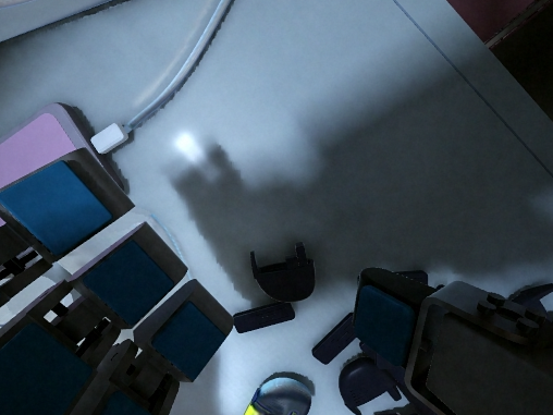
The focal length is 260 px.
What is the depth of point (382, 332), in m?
0.087
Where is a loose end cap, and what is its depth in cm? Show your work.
Location: (299, 285)
Edges: (255, 279), (314, 268)
Size in the image = √((314 - 255)² + (279 - 268)²) = 60 px
Real size ≈ 3.7 cm
Distance = focal length × real size / size in the image = 260 × 3.7 / 60 = 16.0 cm
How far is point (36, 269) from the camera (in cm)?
7.8
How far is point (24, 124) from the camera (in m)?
0.152
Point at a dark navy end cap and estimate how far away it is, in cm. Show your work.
Location: (352, 380)
Edges: (340, 395), (390, 373)
Size in the image = √((390 - 340)² + (395 - 373)²) = 55 px
Real size ≈ 3.6 cm
Distance = focal length × real size / size in the image = 260 × 3.6 / 55 = 17.0 cm
